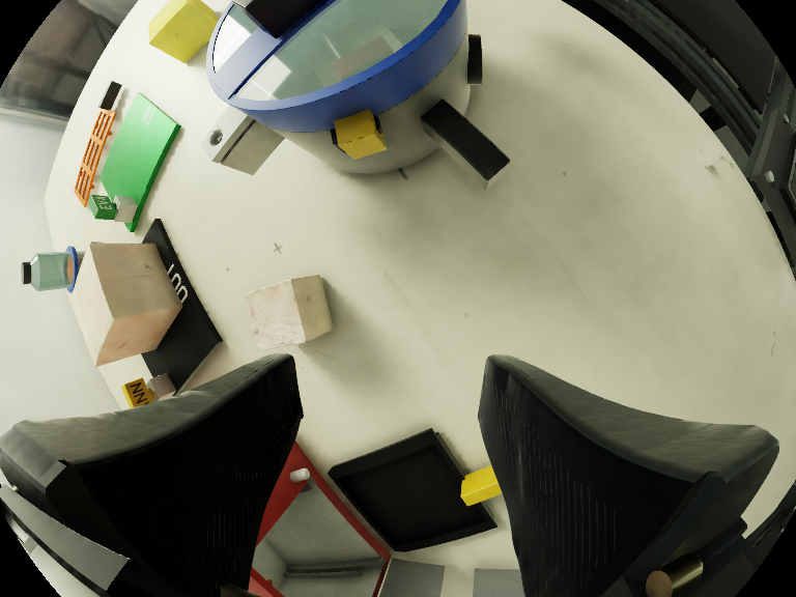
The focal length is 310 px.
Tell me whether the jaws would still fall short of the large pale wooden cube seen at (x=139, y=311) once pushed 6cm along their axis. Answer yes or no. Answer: Yes.
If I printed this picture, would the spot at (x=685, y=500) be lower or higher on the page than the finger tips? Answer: Lower.
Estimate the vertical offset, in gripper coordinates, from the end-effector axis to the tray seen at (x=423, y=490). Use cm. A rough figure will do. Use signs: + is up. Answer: -15
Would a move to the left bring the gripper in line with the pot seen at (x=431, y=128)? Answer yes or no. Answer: No.
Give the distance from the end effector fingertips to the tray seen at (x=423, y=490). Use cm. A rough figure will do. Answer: 18
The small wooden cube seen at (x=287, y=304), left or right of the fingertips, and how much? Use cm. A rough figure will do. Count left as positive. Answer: +6
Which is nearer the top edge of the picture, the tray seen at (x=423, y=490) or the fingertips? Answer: The fingertips.
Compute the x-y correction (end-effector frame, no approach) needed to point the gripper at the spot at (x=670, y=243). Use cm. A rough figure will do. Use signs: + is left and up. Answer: -19, +4
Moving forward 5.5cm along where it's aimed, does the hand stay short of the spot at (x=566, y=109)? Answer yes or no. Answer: Yes.
